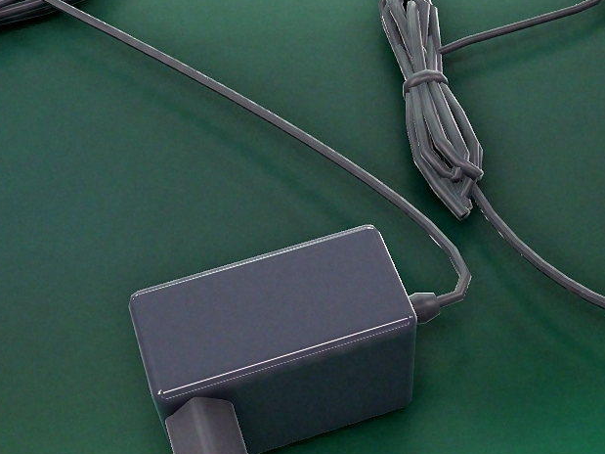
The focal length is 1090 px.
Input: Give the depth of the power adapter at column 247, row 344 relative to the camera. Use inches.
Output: About 8.4 inches.
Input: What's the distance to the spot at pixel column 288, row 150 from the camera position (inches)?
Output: About 11.5 inches.
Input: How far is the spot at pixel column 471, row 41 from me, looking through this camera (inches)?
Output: About 11.9 inches.
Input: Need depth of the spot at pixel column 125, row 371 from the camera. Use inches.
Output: About 10.1 inches.
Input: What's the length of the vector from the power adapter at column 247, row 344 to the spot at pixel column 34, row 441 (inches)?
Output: About 2.6 inches.
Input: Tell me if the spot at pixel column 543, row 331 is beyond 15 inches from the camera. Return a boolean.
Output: False
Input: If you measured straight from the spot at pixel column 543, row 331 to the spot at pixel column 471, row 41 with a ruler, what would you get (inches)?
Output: About 3.5 inches.
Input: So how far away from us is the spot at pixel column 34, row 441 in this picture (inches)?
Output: About 9.7 inches.
